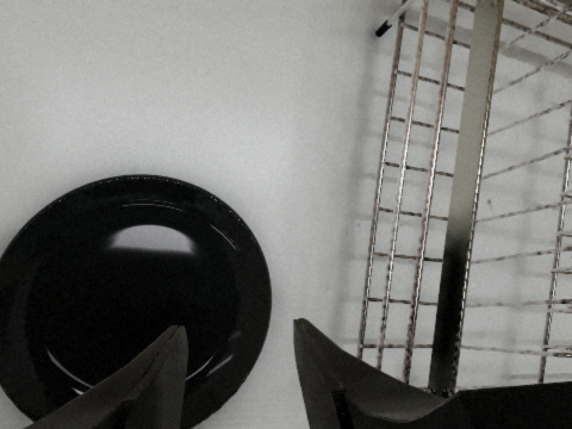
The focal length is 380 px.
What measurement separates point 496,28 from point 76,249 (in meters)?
0.23

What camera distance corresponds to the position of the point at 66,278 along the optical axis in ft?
0.66

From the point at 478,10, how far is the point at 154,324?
232 millimetres

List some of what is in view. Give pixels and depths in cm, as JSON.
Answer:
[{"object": "silver wire dish rack", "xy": [446, 339], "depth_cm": 17.1}]

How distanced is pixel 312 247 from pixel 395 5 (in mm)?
187

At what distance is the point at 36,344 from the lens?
0.637 feet

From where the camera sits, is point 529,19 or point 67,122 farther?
point 529,19

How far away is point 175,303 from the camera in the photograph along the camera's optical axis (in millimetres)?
226

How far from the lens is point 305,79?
25.9 centimetres

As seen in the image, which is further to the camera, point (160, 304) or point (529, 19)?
point (529, 19)

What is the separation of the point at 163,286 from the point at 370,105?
0.624 ft

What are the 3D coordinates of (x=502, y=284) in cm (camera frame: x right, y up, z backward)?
(18.3, -6.0, -34.1)

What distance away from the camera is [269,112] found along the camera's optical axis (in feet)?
0.82

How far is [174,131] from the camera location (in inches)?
8.87

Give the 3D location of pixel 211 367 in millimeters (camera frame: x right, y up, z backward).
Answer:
(-47, -96, -235)

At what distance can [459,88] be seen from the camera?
272mm

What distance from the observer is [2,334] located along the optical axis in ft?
0.60

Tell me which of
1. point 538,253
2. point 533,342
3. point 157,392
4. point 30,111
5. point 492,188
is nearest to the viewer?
point 157,392
